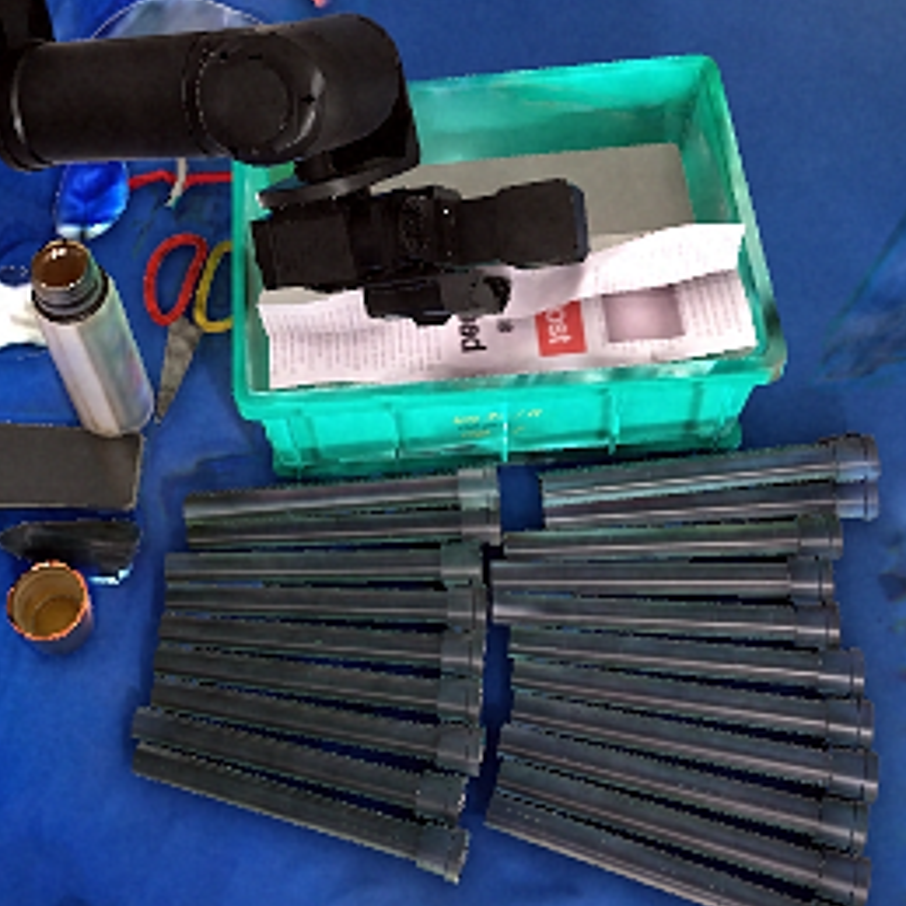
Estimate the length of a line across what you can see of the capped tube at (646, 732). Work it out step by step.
Actual size: about 21.5 cm
Opposite edges: (514, 706), (828, 769)
Size in the image = sqrt((828 - 514)^2 + (769 - 706)^2) = 320 px
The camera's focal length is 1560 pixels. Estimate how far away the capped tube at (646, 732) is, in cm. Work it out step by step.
Distance from the camera = focal length * actual size / size in the image = 1560 * 21.5 / 320 = 104.8 cm
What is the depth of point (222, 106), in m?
0.85
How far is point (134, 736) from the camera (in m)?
1.17
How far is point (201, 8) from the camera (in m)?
1.60
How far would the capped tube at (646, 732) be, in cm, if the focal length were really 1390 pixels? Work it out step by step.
Distance from the camera = focal length * actual size / size in the image = 1390 * 21.5 / 320 = 93.4 cm
